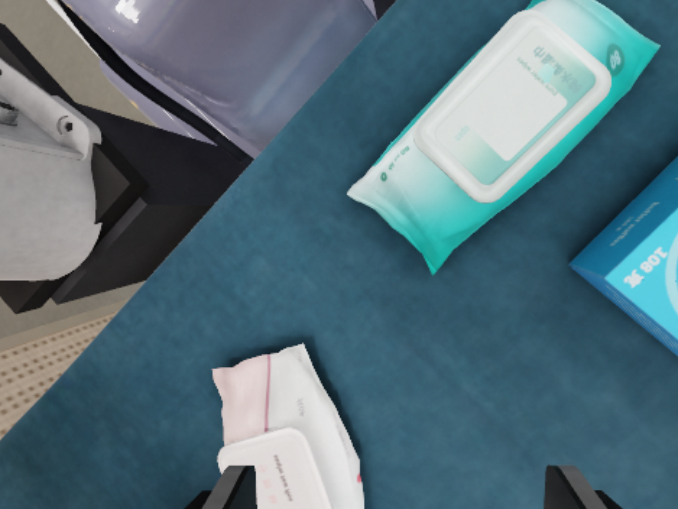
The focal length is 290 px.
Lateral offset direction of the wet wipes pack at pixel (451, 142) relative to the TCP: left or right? right
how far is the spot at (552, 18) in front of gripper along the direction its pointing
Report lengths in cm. 10.6 cm
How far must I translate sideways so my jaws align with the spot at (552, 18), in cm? right 9.9 cm
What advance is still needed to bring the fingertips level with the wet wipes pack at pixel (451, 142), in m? 0.096 m
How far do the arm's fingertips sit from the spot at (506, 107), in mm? 180 mm
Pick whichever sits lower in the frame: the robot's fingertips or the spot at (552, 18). the robot's fingertips
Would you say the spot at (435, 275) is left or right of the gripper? right
